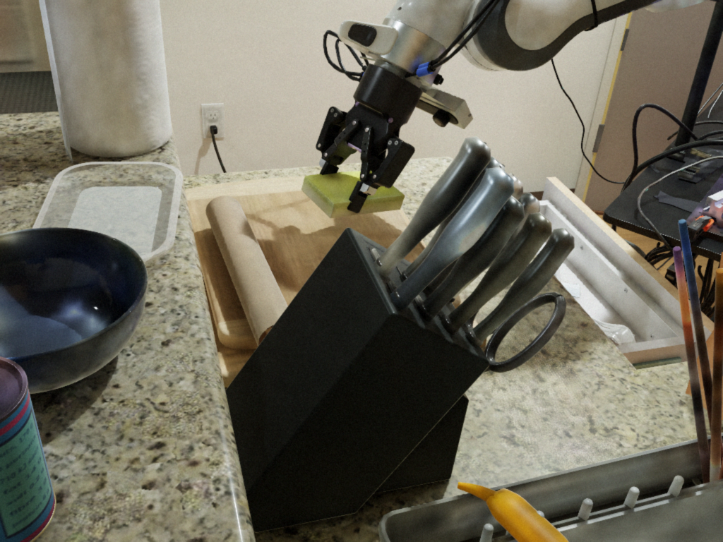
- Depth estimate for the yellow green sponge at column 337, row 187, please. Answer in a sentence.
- The camera is 95.0 centimeters from the yellow green sponge at column 337, row 187.
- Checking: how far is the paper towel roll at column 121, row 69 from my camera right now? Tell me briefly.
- 90.8 centimeters, roughly.
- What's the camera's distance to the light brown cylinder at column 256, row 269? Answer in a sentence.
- It's about 84.1 centimeters away.
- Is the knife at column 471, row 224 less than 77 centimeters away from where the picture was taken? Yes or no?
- yes
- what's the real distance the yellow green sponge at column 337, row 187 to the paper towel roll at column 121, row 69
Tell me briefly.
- About 29.4 centimeters, straight-line.
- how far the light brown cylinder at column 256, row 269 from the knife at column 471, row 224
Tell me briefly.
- Roughly 36.2 centimeters in a straight line.
